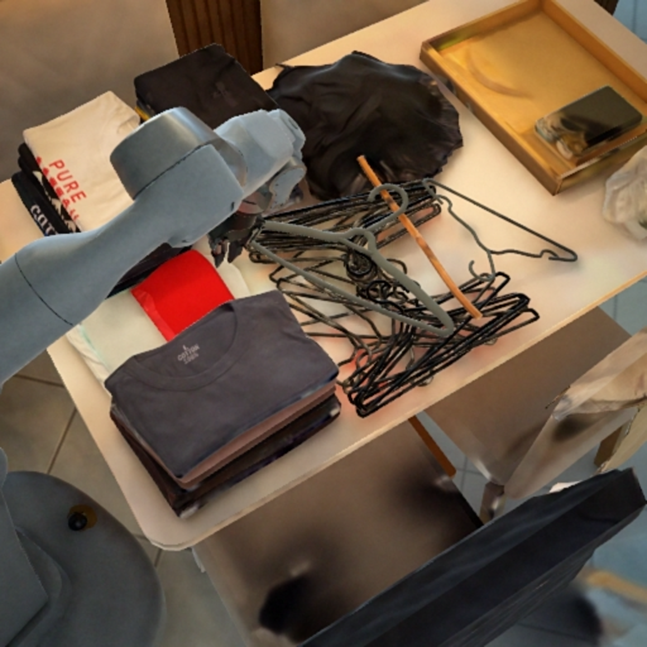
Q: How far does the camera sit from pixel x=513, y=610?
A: About 1.15 m
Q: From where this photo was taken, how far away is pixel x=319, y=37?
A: About 1.99 m
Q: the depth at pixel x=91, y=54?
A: About 1.68 m
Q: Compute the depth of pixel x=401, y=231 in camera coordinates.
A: About 1.52 m
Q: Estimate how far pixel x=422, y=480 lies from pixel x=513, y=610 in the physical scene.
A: About 0.48 m
